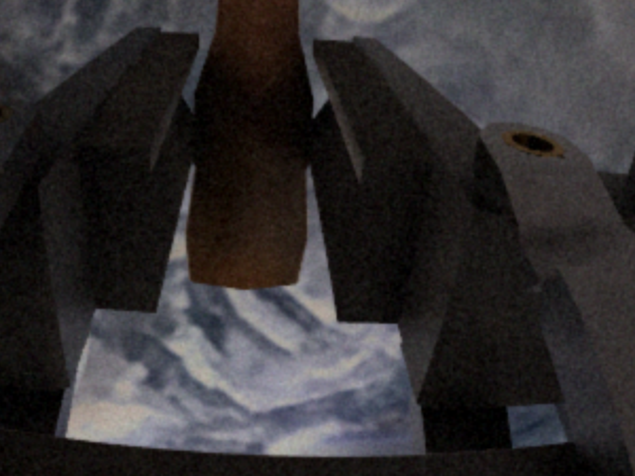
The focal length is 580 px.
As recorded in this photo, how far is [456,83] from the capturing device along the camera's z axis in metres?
0.168

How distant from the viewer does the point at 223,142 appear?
0.101 meters

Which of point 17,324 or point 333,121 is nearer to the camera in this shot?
point 17,324

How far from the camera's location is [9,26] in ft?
0.478

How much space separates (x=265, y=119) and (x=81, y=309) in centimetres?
5.3

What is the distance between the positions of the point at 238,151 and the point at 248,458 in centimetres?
8.2

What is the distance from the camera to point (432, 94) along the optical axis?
3.04 inches

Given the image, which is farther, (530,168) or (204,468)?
(530,168)

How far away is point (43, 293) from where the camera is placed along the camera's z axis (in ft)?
0.159

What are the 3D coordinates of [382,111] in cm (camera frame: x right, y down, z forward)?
(0.8, -1.6, 7.2)

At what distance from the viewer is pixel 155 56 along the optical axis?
0.281 ft

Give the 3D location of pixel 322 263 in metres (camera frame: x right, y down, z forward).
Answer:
(0.002, 0.008, 0.180)

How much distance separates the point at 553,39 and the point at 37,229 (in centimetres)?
16.8

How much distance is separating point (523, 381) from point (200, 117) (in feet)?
0.228

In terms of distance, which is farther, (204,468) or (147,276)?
(147,276)

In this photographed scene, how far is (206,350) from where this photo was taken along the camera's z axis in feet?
0.608

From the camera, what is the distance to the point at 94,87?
2.65 inches
